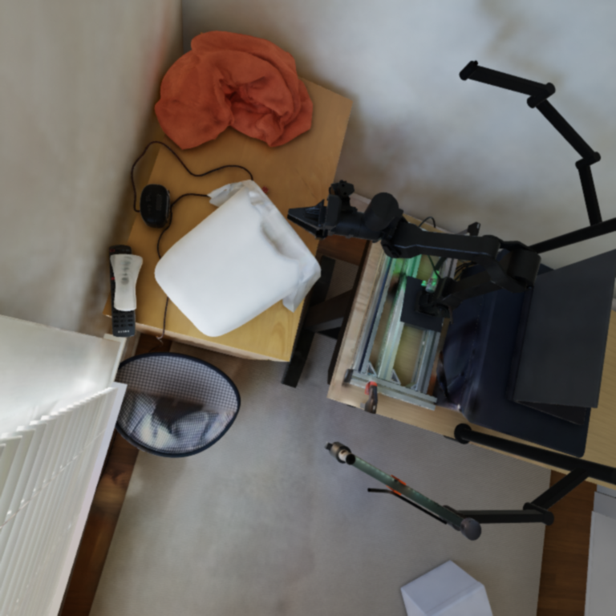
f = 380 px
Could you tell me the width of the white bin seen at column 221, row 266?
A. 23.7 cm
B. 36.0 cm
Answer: A
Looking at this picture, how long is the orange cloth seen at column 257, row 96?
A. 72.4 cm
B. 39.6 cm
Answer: B
